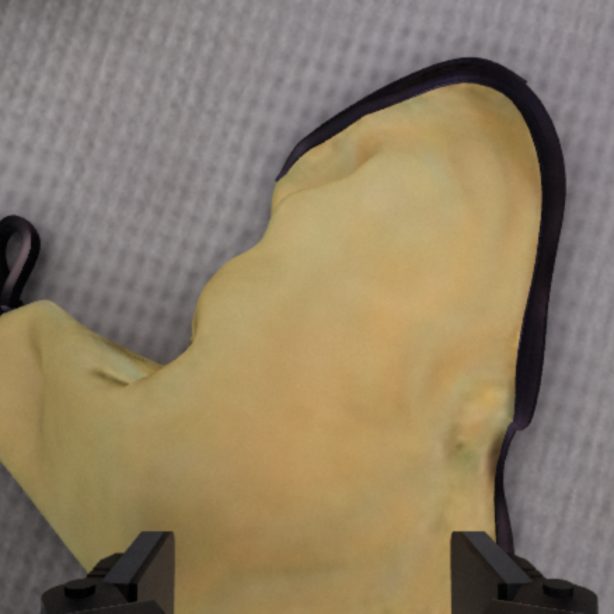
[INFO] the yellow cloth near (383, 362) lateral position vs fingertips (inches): right by 1.2
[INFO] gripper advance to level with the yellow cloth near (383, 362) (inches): 5.1
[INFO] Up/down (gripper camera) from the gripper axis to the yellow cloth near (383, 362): up
